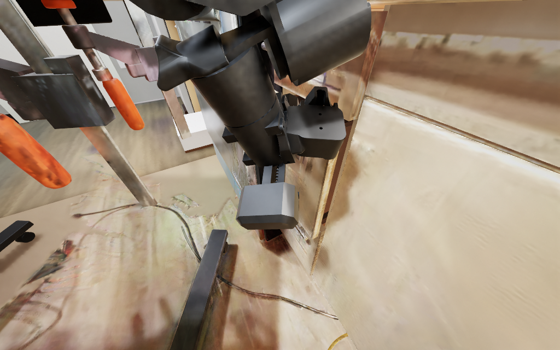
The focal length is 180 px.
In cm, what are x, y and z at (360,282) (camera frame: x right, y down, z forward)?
(17.1, 22.8, 38.6)

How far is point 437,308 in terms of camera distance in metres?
0.244

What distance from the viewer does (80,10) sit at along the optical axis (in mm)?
255

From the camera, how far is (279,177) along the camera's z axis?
20.1 cm

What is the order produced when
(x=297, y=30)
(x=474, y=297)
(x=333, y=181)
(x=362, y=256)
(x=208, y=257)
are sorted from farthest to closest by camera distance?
(x=208, y=257), (x=333, y=181), (x=362, y=256), (x=474, y=297), (x=297, y=30)

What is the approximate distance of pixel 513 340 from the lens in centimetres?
18.0

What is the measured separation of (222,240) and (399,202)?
724mm

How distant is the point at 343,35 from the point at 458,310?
0.323 metres

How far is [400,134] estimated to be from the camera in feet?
0.696

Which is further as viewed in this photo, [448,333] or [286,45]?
[448,333]

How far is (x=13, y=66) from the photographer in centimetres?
13.4

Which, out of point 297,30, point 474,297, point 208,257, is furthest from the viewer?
point 208,257

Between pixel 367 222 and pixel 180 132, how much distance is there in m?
0.380

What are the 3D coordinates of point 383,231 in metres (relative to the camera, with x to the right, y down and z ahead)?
(0.161, 0.088, 0.285)

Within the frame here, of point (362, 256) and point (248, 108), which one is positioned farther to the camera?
point (362, 256)

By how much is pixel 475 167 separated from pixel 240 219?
0.219m

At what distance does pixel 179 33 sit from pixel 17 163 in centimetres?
94.5

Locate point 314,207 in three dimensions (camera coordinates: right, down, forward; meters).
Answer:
(0.072, 0.067, 0.378)

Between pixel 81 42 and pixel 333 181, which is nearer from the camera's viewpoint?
pixel 81 42

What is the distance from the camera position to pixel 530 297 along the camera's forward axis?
15.8 centimetres

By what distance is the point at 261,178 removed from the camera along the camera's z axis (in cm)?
59.7

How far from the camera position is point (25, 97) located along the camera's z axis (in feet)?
0.460
